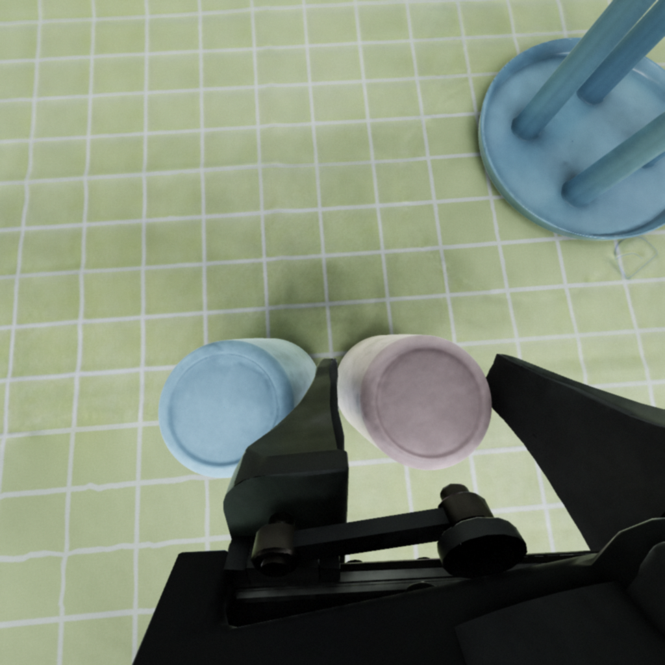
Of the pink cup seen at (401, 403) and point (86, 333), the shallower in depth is the pink cup seen at (401, 403).
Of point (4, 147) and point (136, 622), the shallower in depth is point (136, 622).
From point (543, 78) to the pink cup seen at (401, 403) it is 319 millimeters.
